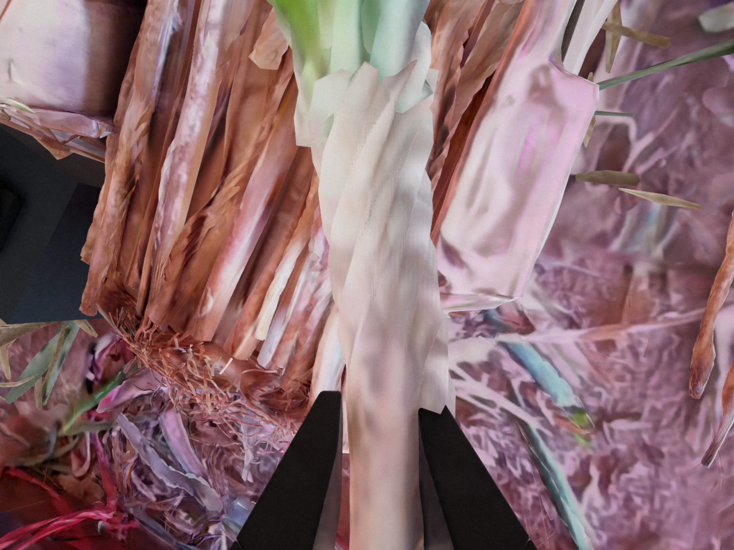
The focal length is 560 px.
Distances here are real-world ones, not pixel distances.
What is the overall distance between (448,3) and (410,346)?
0.201 m

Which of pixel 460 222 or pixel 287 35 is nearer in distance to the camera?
pixel 287 35

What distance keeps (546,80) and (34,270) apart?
449mm

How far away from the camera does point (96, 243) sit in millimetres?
345

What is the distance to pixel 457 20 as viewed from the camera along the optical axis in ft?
0.821

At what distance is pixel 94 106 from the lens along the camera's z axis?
332 millimetres

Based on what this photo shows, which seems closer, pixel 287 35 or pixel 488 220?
pixel 287 35

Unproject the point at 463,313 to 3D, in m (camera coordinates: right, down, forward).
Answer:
(0.048, 0.020, 0.282)

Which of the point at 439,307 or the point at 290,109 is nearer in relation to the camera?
the point at 439,307

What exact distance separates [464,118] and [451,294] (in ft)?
0.485

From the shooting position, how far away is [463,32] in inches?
9.96

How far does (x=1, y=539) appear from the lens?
42.9cm

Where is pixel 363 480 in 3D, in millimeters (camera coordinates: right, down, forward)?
(-1, 38, 102)

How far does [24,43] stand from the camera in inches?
11.17

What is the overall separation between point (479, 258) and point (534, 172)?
0.115 feet

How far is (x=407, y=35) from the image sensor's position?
0.099m

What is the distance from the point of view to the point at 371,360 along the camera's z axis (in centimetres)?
10.2
